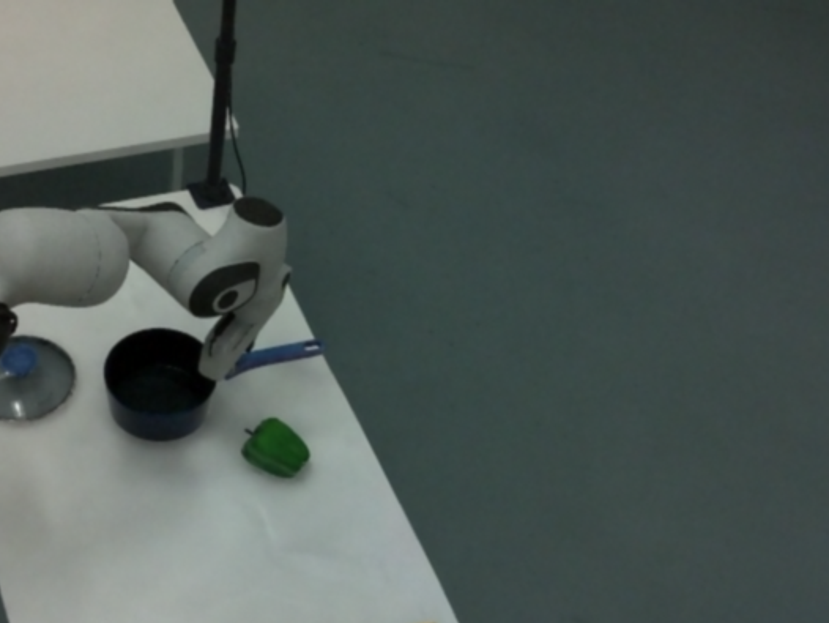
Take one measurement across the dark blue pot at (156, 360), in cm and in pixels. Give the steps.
Real span ≈ 18.4 cm
Opposite edges: (159, 328), (159, 441)
Span in the image = 441 − 328 = 113 px
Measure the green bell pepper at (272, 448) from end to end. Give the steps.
Real span ≈ 10.6 cm
Opposite edges: (247, 429), (300, 469)
Span in the image = √((300 − 247)² + (469 − 429)²) = 66 px
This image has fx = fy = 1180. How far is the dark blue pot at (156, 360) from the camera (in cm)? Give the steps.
Depth = focal length × real span ÷ span in the image = 1180 × 18.4 ÷ 113 = 192.1 cm
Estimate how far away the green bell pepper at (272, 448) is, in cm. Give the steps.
Depth = focal length × real span ÷ span in the image = 1180 × 10.6 ÷ 66 = 189.5 cm
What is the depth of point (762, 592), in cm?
272.6
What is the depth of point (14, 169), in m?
2.179
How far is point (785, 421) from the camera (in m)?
3.054
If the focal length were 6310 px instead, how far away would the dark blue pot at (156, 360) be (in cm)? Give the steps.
Depth = focal length × real span ÷ span in the image = 6310 × 18.4 ÷ 113 = 1027.5 cm
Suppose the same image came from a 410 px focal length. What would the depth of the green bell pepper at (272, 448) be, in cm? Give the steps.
Depth = focal length × real span ÷ span in the image = 410 × 10.6 ÷ 66 = 65.8 cm
